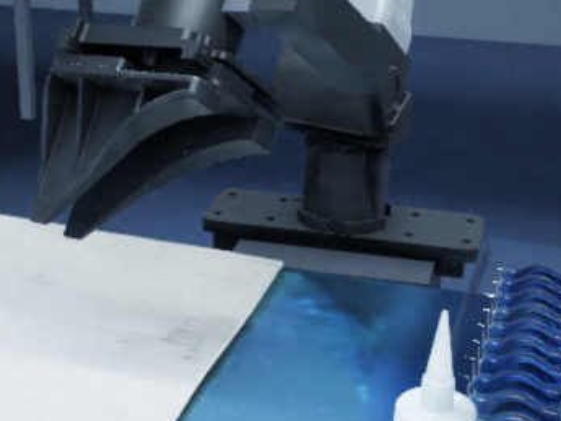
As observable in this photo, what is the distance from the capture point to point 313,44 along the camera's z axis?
504mm

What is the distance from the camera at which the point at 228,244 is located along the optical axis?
2.573ft

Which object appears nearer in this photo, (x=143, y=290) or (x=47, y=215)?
(x=47, y=215)

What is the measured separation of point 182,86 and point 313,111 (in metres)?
0.221

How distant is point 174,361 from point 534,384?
19.5 centimetres

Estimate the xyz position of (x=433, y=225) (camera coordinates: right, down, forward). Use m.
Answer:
(0.110, 0.011, 0.780)

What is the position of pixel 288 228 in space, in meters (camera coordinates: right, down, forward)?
(0.006, 0.013, 0.766)

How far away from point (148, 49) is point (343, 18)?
10.0 cm

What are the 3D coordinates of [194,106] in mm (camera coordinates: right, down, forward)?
(-41, -49, 509)

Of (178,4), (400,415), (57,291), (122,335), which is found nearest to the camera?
(400,415)

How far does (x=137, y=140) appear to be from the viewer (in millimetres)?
533

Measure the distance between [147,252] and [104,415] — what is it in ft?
0.677

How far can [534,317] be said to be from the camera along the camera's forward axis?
60.5 centimetres

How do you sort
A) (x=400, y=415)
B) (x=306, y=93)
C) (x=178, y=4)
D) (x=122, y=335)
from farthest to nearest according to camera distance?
(x=306, y=93) → (x=122, y=335) → (x=178, y=4) → (x=400, y=415)

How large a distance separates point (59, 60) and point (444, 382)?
29.9 centimetres

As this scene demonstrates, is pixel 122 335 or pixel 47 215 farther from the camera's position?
pixel 122 335

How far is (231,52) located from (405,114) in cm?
22.3

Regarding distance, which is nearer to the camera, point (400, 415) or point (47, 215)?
point (400, 415)

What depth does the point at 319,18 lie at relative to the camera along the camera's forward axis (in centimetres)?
48.8

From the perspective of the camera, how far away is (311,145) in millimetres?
757

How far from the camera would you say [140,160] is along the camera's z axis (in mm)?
570

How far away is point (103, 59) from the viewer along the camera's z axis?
0.535 metres

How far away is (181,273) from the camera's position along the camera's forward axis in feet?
2.312
